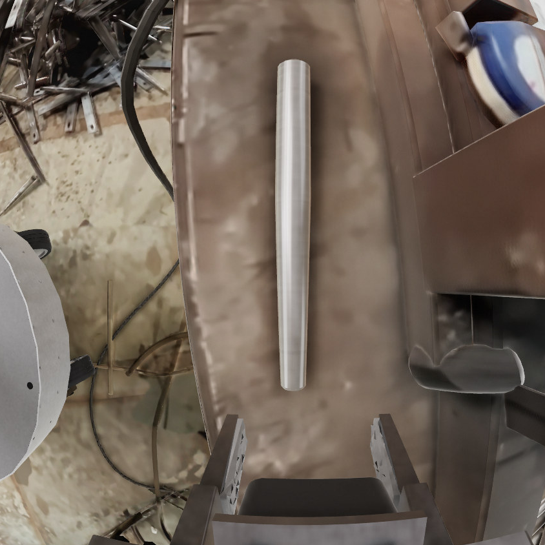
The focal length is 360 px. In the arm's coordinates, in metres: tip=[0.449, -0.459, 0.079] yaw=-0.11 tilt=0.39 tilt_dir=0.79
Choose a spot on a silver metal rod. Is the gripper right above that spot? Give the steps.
Silver metal rod: pixel (294, 215)
Going straight down, the gripper lands at: (289, 404)
Gap right in the image ≈ -0.002 m
Gap up in the image ≈ 0.084 m
Image right, in the arm's axes = (cos(yaw), sin(yaw)) = (cos(-0.11), sin(-0.11)) = (0.994, -0.110)
Image up, in the arm's axes = (-sin(yaw), cos(yaw)) = (0.110, 0.994)
Move = gap right · image right + gap up · image up = -0.002 · (0.994, -0.110) + 0.084 · (0.110, 0.994) = (0.007, 0.084) m
Goal = tip + move = (0.449, -0.459) + (0.007, 0.084) = (0.456, -0.375) m
Length of the move = √(0.007² + 0.084²) = 0.084 m
Lined up (within 0.02 m)? 0.084 ≥ 0.02, so no
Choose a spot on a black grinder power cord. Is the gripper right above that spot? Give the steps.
Black grinder power cord: pixel (150, 159)
Going straight down, the gripper lands at: (289, 404)
Gap right in the image ≈ -0.089 m
Gap up in the image ≈ 0.160 m
Image right, in the arm's axes = (cos(yaw), sin(yaw)) = (cos(-0.11), sin(-0.11)) = (0.994, -0.110)
Image up, in the arm's axes = (-sin(yaw), cos(yaw)) = (0.110, 0.994)
Move = gap right · image right + gap up · image up = -0.089 · (0.994, -0.110) + 0.160 · (0.110, 0.994) = (-0.071, 0.169) m
Goal = tip + move = (0.449, -0.459) + (-0.071, 0.169) = (0.378, -0.290) m
Length of the move = √((-0.071)² + 0.169²) = 0.183 m
Lined up (within 0.02 m)? 0.183 ≥ 0.02, so no
